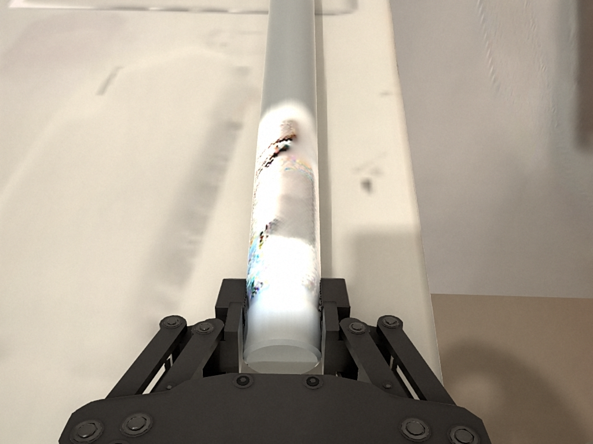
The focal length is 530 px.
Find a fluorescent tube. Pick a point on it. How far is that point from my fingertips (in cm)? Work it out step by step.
Where the fingertips would meet: at (283, 292), depth ≈ 18.0 cm
Fluorescent tube: at (291, 114), depth ≈ 21.0 cm
Forward = object depth - fingertip depth = 21.0 - 18.0 = 3.0 cm
Right of the fingertips ≈ 0.2 cm
Down from the fingertips ≈ -6.7 cm
Straight-line distance = sqrt(forward^2 + right^2 + down^2) = sqrt(3.0^2 + 0.2^2 + (-6.7)^2) = 7.3 cm
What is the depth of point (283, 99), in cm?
21.7
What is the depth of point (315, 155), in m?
0.206
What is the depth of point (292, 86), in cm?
22.3
